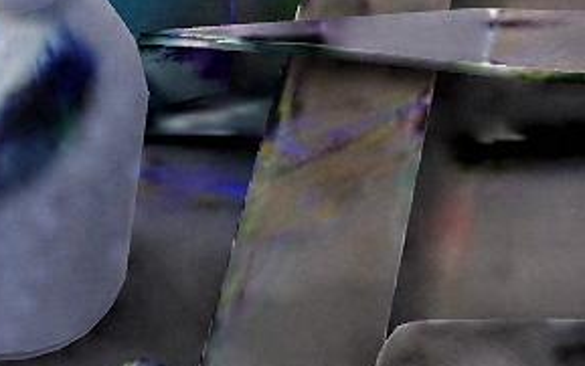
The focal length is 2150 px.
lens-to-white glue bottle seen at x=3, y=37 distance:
12 inches.
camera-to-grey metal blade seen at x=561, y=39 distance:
15 inches.
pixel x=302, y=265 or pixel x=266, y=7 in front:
Pixel x=302, y=265.
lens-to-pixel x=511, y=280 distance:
14 inches.
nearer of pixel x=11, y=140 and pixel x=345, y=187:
Pixel x=11, y=140.
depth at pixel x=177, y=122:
15 inches.
